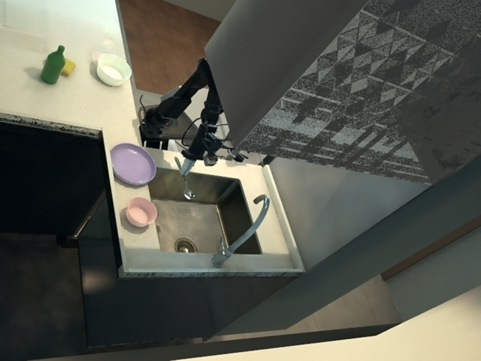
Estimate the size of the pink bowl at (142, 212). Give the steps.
Real span ≈ 12.2 cm
Opposite edges: (126, 211), (157, 211)
Apparent span = 157 - 126 = 31 px
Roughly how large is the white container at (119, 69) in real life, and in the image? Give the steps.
Real span ≈ 15.5 cm
Opposite edges: (99, 57), (123, 81)
Apparent span = √((123 - 99)² + (81 - 57)²) = 34 px
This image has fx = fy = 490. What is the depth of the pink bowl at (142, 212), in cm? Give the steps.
Depth = focal length × real span / apparent span = 490 × 12.2 / 31 = 192.8 cm
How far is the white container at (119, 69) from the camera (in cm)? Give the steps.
Depth = focal length × real span / apparent span = 490 × 15.5 / 34 = 223.4 cm
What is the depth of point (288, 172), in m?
2.29
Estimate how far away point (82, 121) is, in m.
1.96
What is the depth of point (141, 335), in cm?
239.7
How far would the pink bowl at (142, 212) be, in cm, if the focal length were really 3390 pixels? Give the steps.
Depth = focal length × real span / apparent span = 3390 × 12.2 / 31 = 1334.1 cm
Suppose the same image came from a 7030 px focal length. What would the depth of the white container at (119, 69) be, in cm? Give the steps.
Depth = focal length × real span / apparent span = 7030 × 15.5 / 34 = 3204.9 cm
